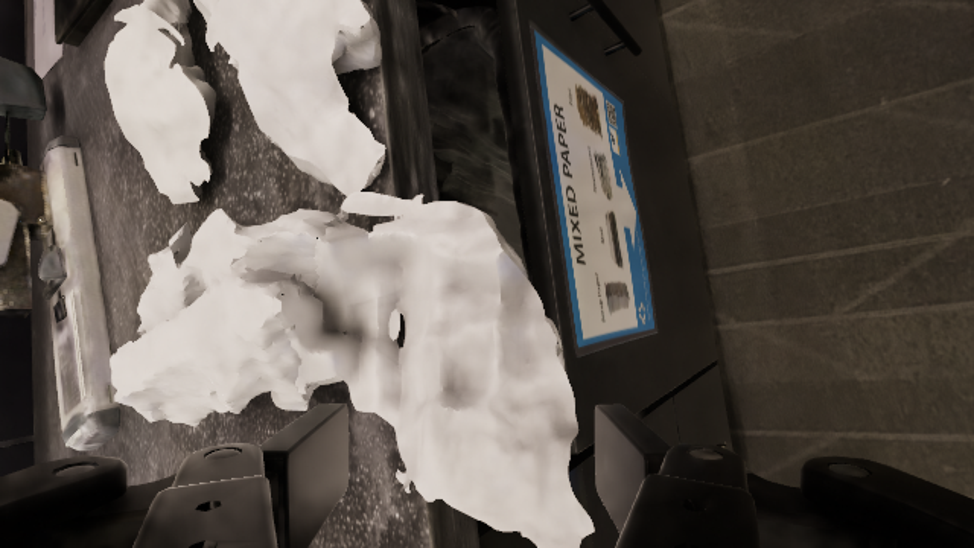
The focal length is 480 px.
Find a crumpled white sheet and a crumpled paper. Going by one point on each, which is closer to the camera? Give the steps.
Crumpled white sheet: at (286, 41), depth ≈ 21.8 cm
Crumpled paper: at (146, 95), depth ≈ 31.0 cm
Compare the depths: 21.8 < 31.0
Closer: crumpled white sheet
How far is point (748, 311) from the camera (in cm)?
91.2
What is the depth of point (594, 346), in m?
0.42
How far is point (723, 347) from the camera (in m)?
0.94
